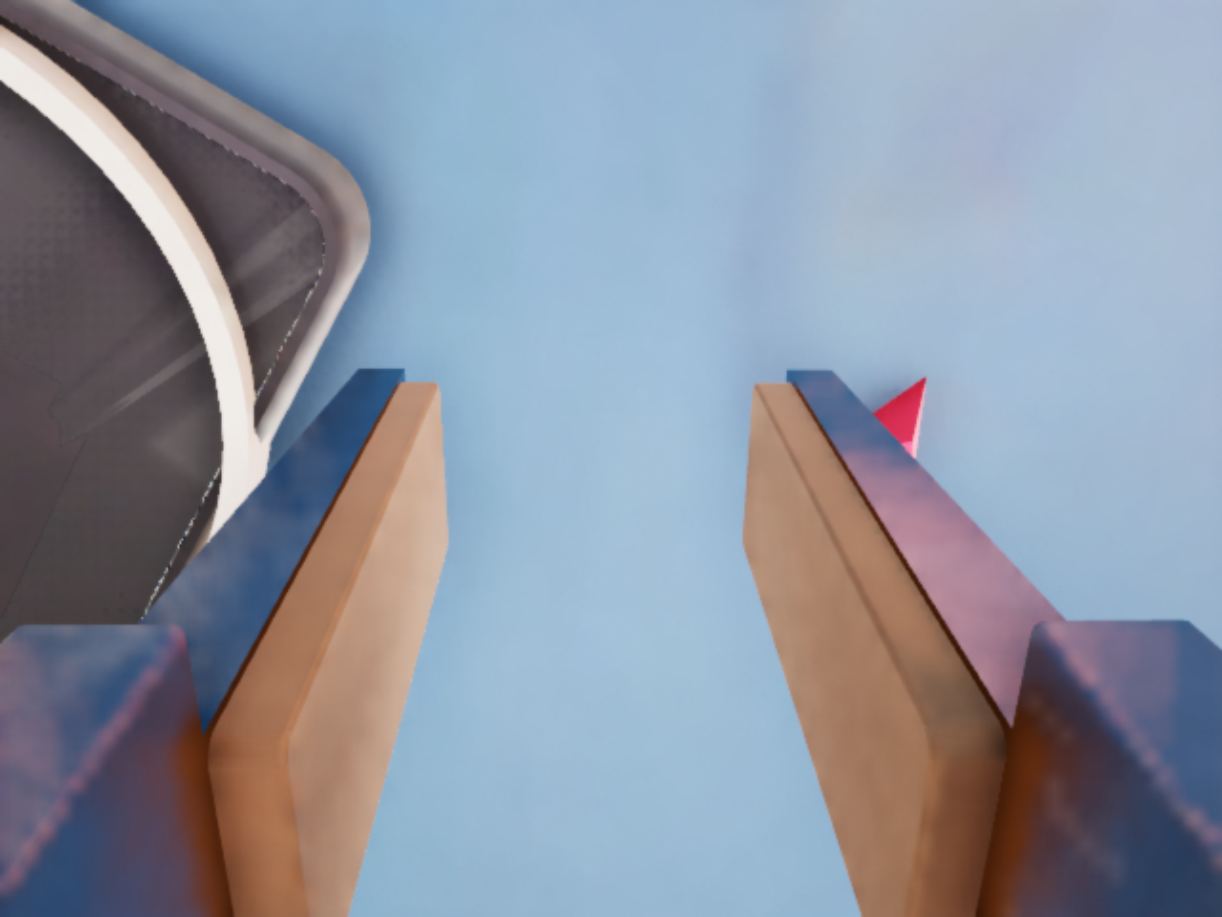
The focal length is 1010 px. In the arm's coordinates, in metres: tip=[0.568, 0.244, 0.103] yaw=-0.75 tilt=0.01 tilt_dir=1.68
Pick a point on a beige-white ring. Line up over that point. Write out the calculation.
Beige-white ring: at (37, 73)
Going straight down, the gripper lands at: (593, 341)
Error right in the image ≈ -0.051 m
Error up in the image ≈ 0.030 m
Image right, in the arm's axes = (cos(yaw), sin(yaw)) = (cos(-0.75), sin(-0.75)) = (0.732, -0.682)
Image up, in the arm's axes = (-sin(yaw), cos(yaw)) = (0.682, 0.732)
Move = error right × image right + error up × image up = -0.051 × (0.732, -0.682) + 0.030 × (0.682, 0.732) = (-0.017, 0.057) m
Target = tip + move = (0.568, 0.244) + (-0.017, 0.057) = (0.551, 0.301) m
Distance to move = √((-0.017)² + 0.057²) = 0.059 m
Lined up already (within 0.02 m)? 0.059 ≥ 0.02, so no
